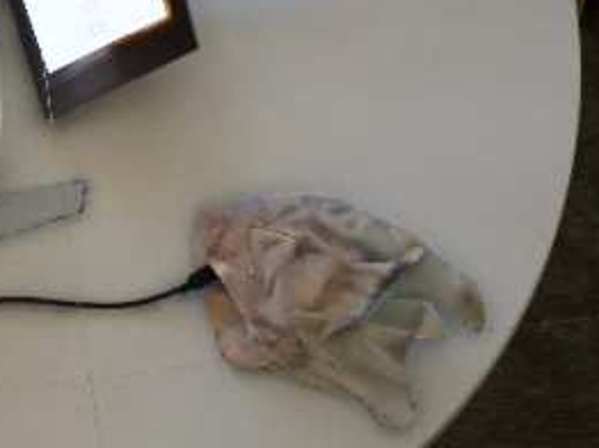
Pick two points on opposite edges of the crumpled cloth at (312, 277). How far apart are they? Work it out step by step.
Physical span ≈ 21.3 cm
Opposite edges: (208, 284), (404, 271)
Span in pixels = √((404 − 208)² + (284 − 271)²) = 196 px
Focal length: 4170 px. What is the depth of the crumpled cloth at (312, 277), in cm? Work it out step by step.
Distance = focal length × physical span ÷ span in pixels = 4170 × 21.3 ÷ 196 = 453.2 cm
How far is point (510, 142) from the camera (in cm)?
447.3
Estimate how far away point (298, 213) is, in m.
4.389
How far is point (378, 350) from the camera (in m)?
4.288
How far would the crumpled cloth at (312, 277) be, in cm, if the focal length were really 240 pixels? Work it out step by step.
Distance = focal length × physical span ÷ span in pixels = 240 × 21.3 ÷ 196 = 26.1 cm
